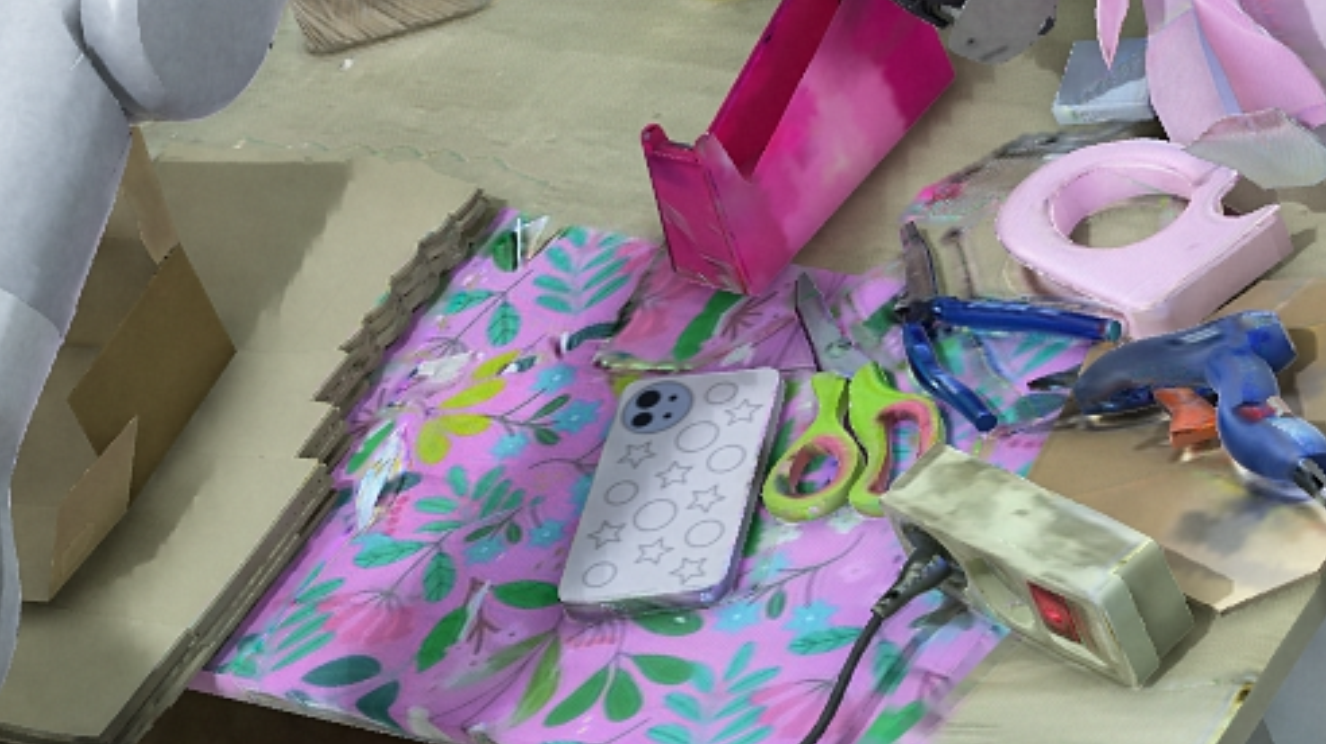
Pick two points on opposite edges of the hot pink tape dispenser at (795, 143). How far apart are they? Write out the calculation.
True size ≈ 7.7 cm
Edge pixels: (732, 86), (851, 193)
Size in the image = √((851 - 732)² + (193 - 86)²) = 160 px
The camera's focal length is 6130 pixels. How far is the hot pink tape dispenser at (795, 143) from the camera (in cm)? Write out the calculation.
Depth = focal length · true size / size in the image = 6130 · 7.7 / 160 = 295.0 cm
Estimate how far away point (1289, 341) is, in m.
2.719
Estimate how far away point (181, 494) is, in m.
2.915
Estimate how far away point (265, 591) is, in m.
2.868
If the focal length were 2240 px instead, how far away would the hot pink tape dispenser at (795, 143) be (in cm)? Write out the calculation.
Depth = focal length · true size / size in the image = 2240 · 7.7 / 160 = 107.8 cm
